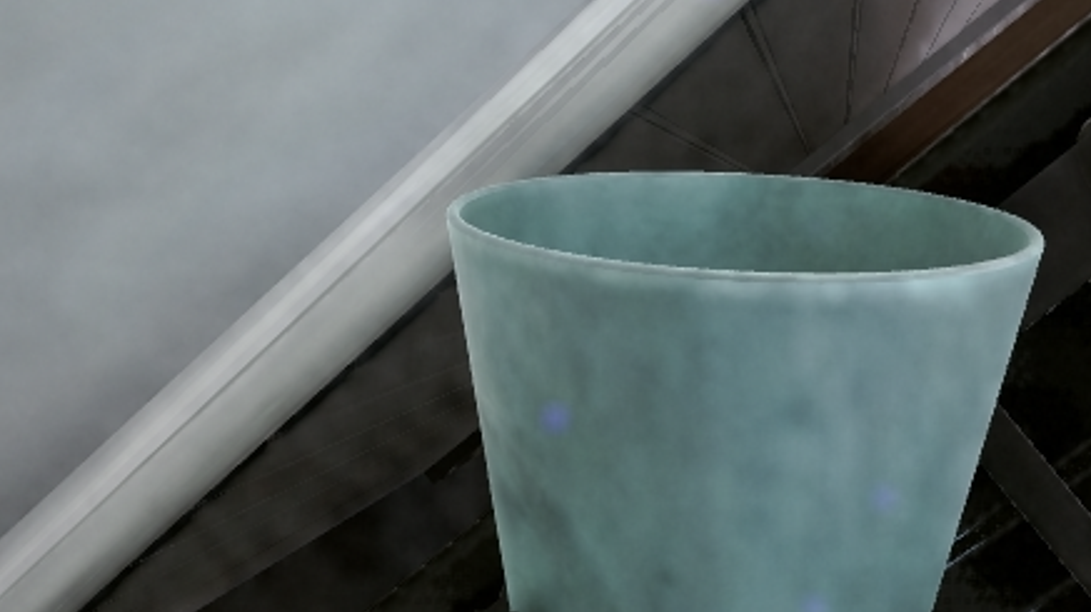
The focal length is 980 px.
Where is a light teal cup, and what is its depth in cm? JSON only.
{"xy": [685, 463], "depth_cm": 12.2}
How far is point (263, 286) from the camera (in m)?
0.218
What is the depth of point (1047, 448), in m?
0.224
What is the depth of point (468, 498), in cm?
111.7
